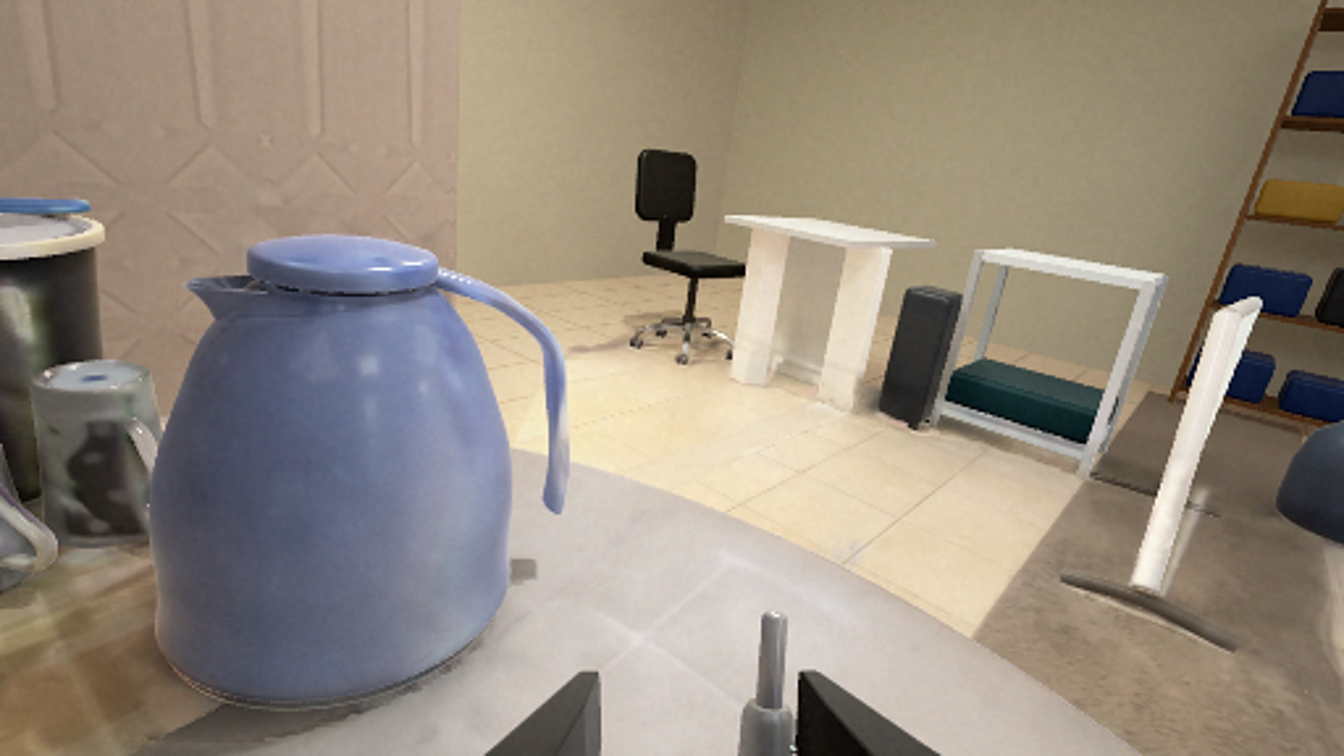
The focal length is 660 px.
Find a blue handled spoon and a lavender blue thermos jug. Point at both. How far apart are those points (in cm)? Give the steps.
Blue handled spoon: pixel (72, 203), depth ~ 39.3 cm
Lavender blue thermos jug: pixel (334, 497), depth ~ 23.4 cm
Gap in the image plane ~ 27.8 cm
Depth gap = 39.3 - 23.4 = 15.9 cm
Straight-line distance = sqrt(gap in the image plane**2 + depth gap**2) = sqrt(27.8**2 + 15.9**2) = 32.0 cm
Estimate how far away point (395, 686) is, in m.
0.27
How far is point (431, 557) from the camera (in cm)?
25.8
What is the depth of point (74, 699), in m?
0.25
